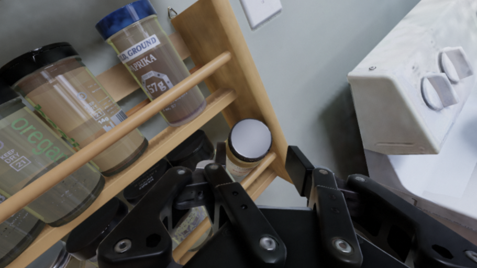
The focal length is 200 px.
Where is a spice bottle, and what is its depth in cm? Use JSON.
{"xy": [147, 65], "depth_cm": 16.9}
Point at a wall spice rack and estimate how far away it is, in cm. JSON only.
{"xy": [227, 64], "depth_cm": 19.6}
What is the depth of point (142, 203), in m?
0.087
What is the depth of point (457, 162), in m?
0.366
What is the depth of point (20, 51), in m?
0.173
